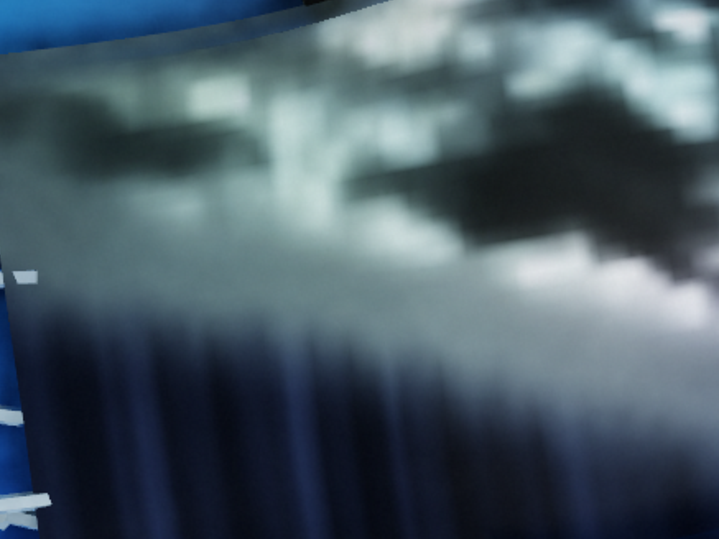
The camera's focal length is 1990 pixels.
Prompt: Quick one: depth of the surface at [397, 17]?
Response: roughly 31.4 cm

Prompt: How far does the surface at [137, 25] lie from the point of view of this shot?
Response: roughly 34.4 cm

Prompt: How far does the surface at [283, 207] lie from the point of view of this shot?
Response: roughly 31.0 cm

